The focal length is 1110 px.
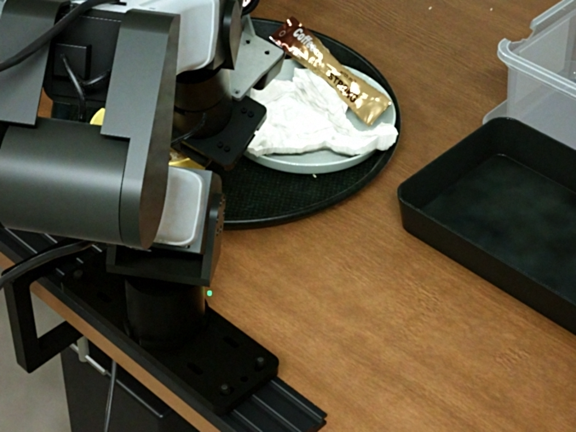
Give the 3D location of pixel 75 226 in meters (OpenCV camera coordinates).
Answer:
(-0.110, 0.005, 0.577)

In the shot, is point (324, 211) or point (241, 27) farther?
point (324, 211)

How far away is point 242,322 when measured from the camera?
0.95 metres

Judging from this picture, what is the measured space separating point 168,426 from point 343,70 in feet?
1.51

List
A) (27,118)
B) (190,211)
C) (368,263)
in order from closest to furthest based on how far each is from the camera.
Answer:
1. (27,118)
2. (190,211)
3. (368,263)

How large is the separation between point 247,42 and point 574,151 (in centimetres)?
34.2

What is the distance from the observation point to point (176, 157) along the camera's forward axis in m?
1.05

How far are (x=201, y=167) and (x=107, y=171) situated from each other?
486mm

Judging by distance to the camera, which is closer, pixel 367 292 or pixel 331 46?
pixel 367 292

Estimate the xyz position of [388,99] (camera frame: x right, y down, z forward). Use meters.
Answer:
(0.103, -0.119, 1.136)

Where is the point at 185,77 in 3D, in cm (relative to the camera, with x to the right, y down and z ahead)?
(-7.9, -10.6, 85.3)

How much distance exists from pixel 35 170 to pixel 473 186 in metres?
0.62

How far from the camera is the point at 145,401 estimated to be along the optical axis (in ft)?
4.21

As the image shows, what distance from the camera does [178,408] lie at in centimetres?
90.5

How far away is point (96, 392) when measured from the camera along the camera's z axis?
1.36 m

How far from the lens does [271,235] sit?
1038mm

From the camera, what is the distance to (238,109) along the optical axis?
95.9 cm

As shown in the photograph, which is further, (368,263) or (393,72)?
(393,72)

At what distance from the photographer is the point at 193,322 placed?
2.907ft

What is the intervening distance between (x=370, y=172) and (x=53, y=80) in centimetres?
50.8

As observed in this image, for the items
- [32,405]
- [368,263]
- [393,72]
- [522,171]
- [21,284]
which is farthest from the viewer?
[32,405]

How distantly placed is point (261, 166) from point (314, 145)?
5.8 cm

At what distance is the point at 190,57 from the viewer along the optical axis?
2.415 ft
